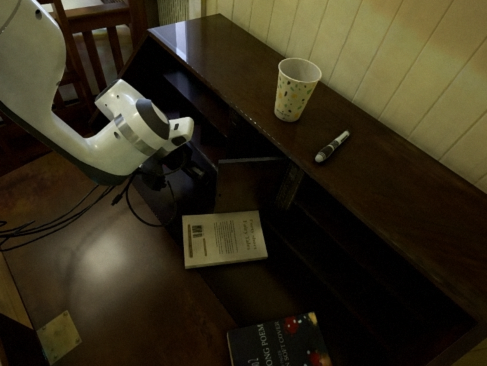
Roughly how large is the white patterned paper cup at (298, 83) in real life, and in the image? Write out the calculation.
Real size ≈ 12.9 cm
Edges: (295, 120), (301, 58)
Apparent size = sqrt((301 - 295)^2 + (120 - 58)^2) = 62 px
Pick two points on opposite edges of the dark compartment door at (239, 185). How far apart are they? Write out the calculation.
Real size ≈ 14.9 cm
Edges: (216, 185), (277, 185)
Apparent size = 277 - 216 = 61 px
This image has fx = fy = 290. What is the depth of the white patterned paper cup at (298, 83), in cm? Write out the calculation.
Depth = focal length * real size / apparent size = 290 * 12.9 / 62 = 60.3 cm
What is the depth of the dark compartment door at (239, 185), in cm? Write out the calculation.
Depth = focal length * real size / apparent size = 290 * 14.9 / 61 = 70.8 cm
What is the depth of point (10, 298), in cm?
130.7
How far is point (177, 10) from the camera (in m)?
1.252
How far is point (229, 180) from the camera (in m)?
0.632
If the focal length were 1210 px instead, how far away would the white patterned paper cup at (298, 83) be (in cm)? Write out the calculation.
Depth = focal length * real size / apparent size = 1210 * 12.9 / 62 = 251.8 cm
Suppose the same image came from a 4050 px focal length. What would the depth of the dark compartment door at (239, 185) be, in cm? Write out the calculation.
Depth = focal length * real size / apparent size = 4050 * 14.9 / 61 = 989.3 cm
